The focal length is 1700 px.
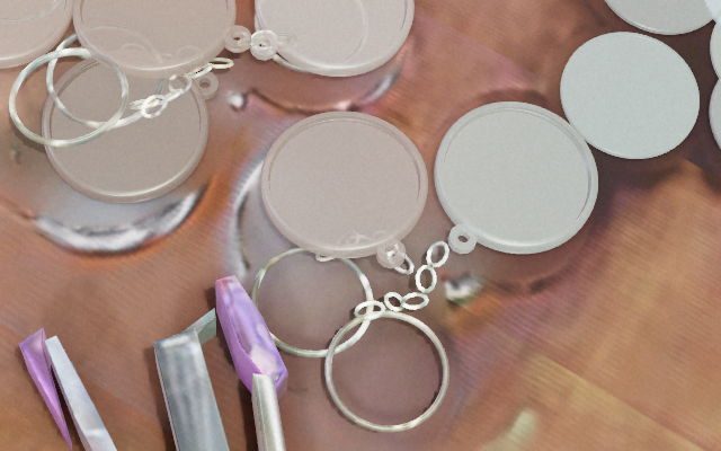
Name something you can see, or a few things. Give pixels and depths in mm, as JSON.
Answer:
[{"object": "grey disc", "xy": [605, 107], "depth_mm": 442}, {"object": "stapler", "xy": [248, 324], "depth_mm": 390}, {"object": "keychain", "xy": [355, 161], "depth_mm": 428}]

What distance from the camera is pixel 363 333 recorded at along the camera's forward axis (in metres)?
0.411

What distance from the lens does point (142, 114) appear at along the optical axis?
42.3cm

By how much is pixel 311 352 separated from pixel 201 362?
0.104ft

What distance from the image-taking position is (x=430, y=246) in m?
0.420

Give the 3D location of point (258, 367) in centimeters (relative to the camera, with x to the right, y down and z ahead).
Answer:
(-2.3, 3.2, 38.6)

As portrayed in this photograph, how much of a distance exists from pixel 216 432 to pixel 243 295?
1.30 inches

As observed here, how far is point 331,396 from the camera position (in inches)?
15.85

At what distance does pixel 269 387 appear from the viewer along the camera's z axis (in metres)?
0.384

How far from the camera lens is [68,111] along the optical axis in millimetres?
427

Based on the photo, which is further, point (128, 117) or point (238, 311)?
point (128, 117)

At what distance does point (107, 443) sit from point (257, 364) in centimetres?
3.8

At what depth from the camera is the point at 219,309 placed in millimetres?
406

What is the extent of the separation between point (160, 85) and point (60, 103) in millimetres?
25

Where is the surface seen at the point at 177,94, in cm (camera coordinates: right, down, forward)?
(-4.6, -3.3, 42.5)

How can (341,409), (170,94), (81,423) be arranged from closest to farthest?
(81,423) → (341,409) → (170,94)

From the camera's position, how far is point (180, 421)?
1.252 feet
